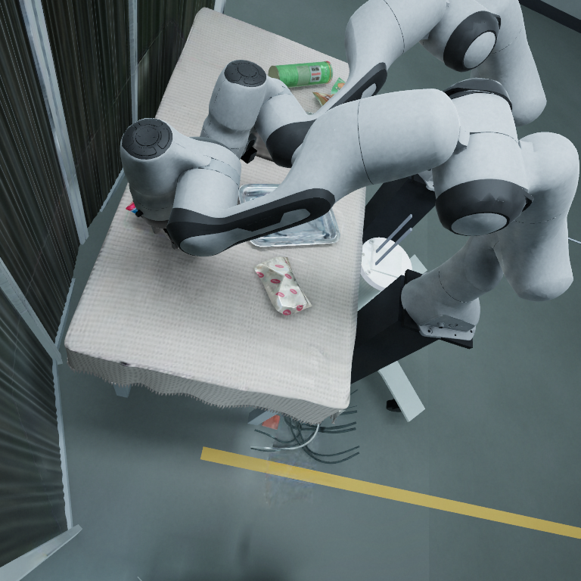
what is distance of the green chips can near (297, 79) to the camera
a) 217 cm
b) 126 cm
b)
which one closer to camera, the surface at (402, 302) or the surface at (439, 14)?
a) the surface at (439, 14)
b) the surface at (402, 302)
a)
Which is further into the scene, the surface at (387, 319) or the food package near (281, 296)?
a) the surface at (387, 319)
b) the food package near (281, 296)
a)
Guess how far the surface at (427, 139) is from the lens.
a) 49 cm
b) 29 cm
a)
